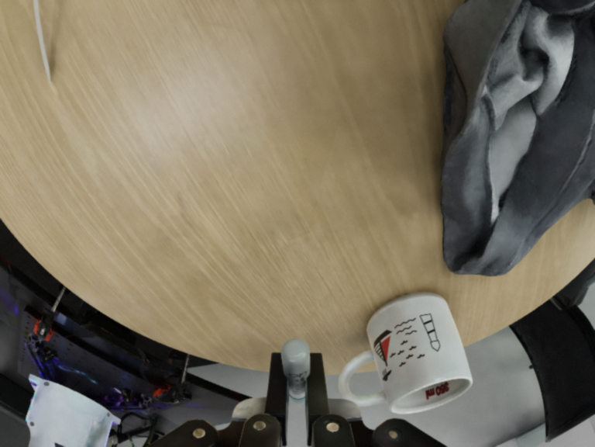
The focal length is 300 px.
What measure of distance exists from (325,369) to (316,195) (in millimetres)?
282

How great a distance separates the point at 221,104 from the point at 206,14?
61 mm

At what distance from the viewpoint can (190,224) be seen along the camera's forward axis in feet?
0.760

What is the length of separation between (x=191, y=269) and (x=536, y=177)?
31.9 centimetres

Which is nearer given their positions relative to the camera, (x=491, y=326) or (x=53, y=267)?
(x=53, y=267)

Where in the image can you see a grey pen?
(296, 370)

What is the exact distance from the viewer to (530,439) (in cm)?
64.9

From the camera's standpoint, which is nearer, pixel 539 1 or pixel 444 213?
pixel 539 1

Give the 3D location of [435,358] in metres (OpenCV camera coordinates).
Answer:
(0.124, 0.121, 0.227)

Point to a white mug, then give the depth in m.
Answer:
[439,375], 0.214 m

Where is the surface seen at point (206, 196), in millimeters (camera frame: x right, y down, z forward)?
(-69, -20, 217)

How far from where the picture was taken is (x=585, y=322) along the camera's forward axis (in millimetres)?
489

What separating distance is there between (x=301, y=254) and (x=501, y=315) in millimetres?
322

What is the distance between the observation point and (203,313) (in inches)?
11.78

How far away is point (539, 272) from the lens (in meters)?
0.295

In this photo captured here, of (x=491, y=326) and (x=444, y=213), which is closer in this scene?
(x=444, y=213)

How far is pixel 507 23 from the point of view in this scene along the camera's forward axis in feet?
0.283

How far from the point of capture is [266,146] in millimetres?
197

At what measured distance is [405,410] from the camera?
0.845 ft
